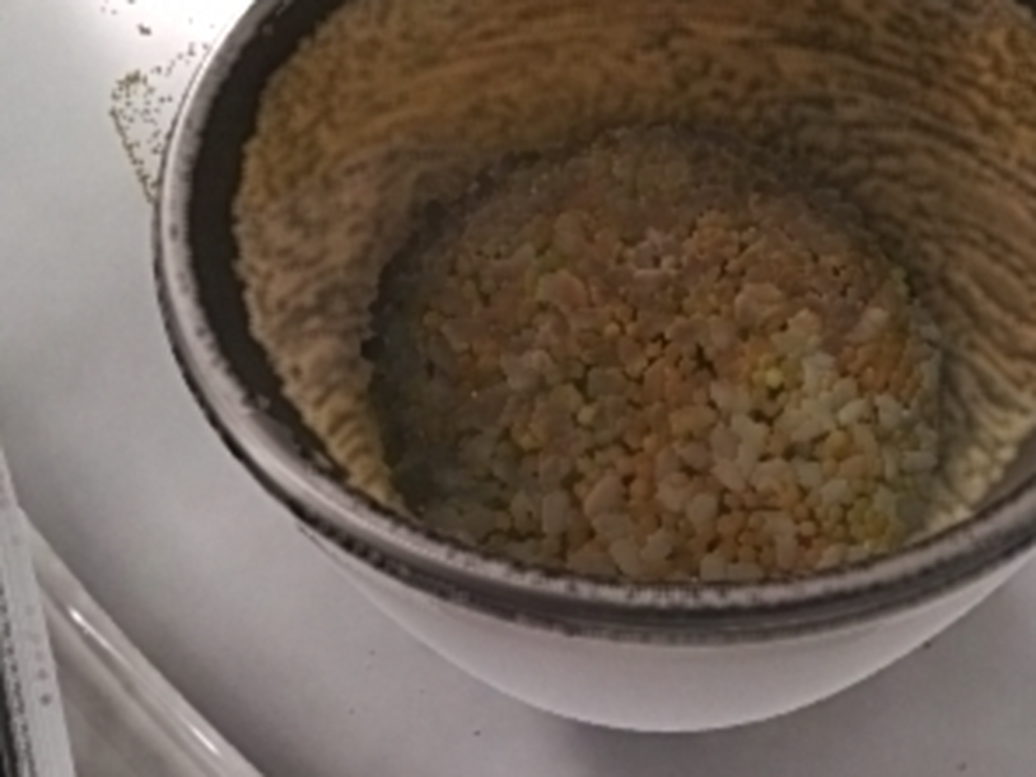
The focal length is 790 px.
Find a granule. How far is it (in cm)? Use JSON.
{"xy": [477, 460], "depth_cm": 7.4}
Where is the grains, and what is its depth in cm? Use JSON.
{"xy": [673, 386], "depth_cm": 7.6}
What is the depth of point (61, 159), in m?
0.142
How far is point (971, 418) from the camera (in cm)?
7.2
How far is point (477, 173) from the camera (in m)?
0.084
